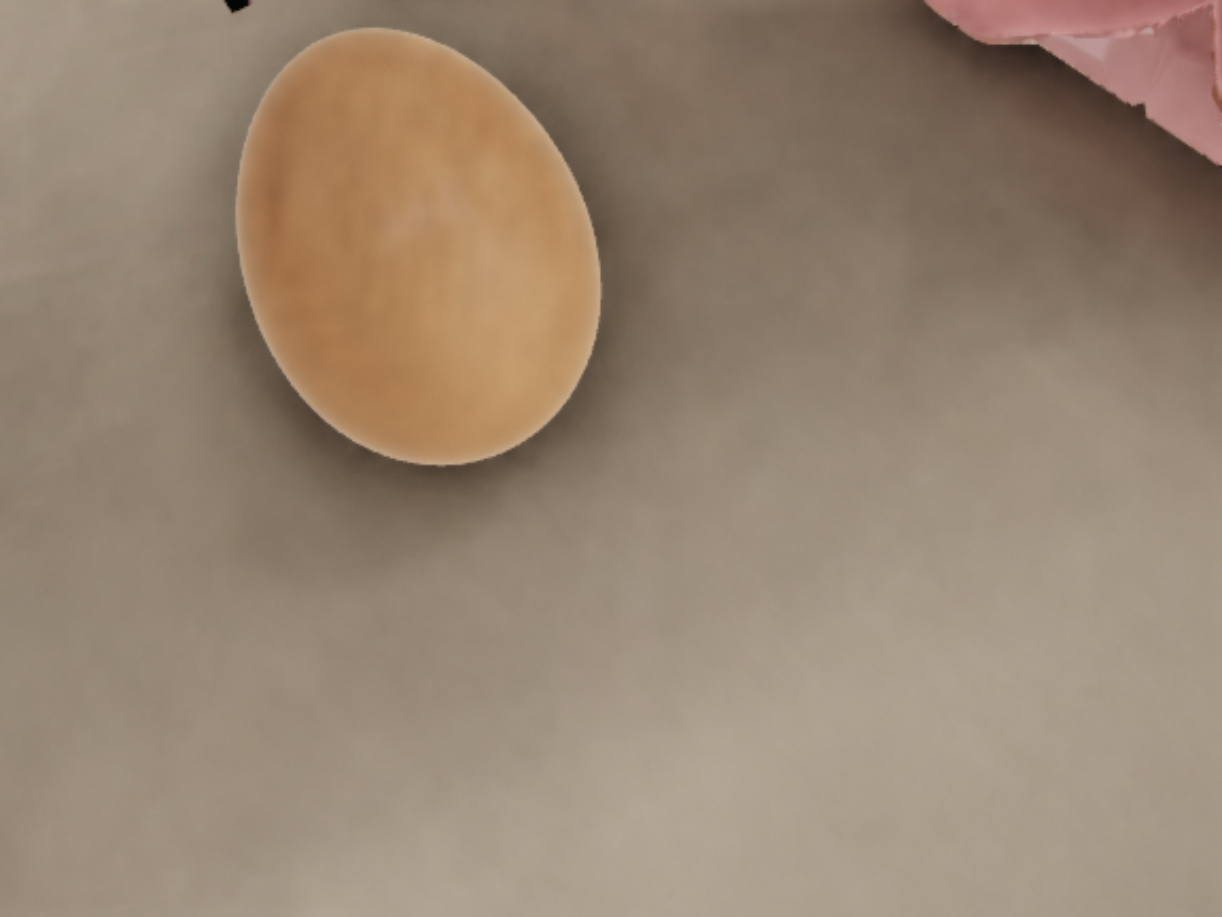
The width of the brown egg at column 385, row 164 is 39mm.
